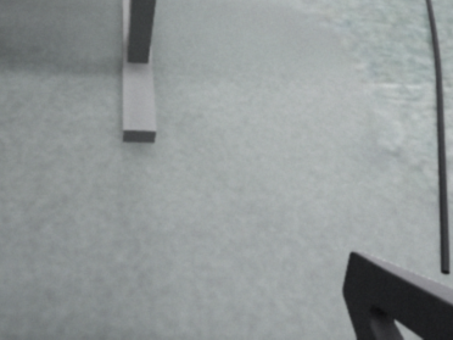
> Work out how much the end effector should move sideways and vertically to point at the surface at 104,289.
0.082 m to the left, 0.279 m down
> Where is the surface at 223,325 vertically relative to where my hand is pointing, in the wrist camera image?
0.318 m down
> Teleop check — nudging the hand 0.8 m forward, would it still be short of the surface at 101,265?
no
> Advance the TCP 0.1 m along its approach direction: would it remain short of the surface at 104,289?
yes
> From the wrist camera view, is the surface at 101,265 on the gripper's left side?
yes
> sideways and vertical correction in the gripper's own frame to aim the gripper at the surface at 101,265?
0.088 m to the left, 0.262 m down
